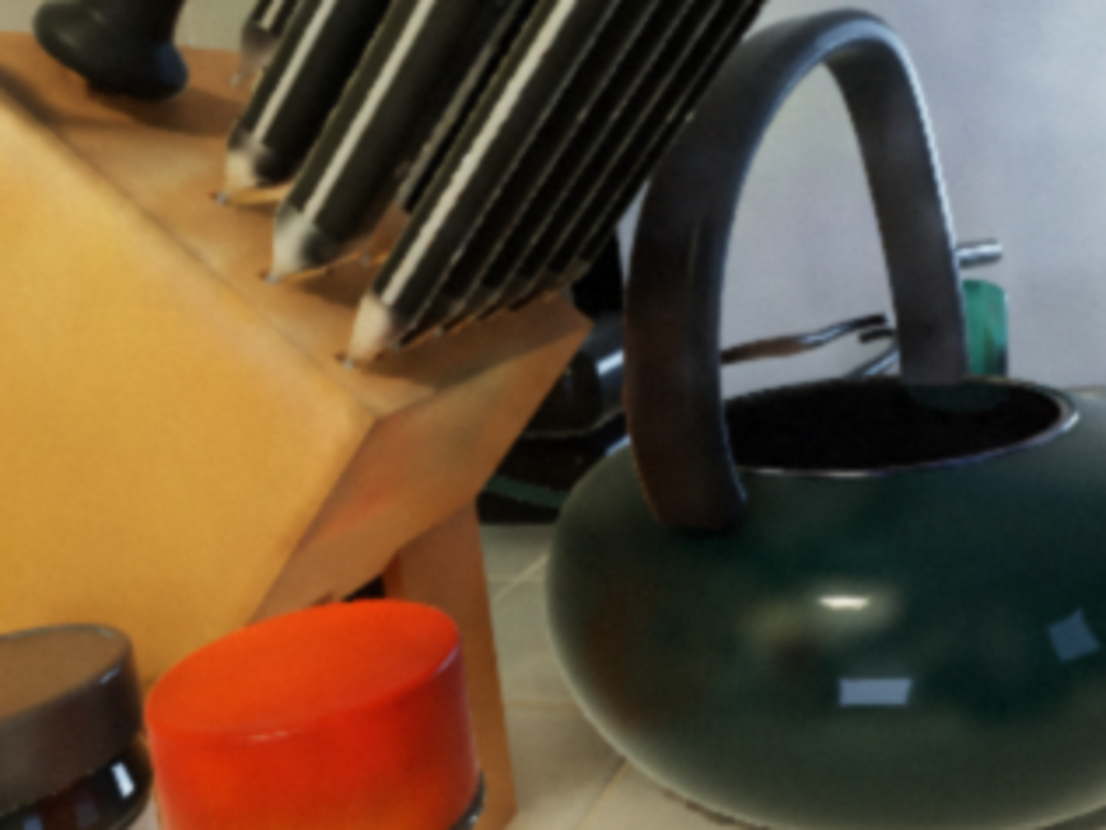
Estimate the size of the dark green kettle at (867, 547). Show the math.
Actual size ~ 17.4 cm
Opposite edges: (633, 229), (1068, 818)
Size in the image = sqrt((1068 - 633)**2 + (818 - 229)**2) = 732 px
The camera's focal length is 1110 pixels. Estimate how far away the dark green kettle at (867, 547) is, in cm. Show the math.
Distance from the camera = focal length * actual size / size in the image = 1110 * 17.4 / 732 = 26.4 cm
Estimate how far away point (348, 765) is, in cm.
14.0
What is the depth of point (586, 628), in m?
0.30
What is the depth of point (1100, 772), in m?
0.26
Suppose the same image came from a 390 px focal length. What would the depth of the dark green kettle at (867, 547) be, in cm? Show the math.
Distance from the camera = focal length * actual size / size in the image = 390 * 17.4 / 732 = 9.3 cm
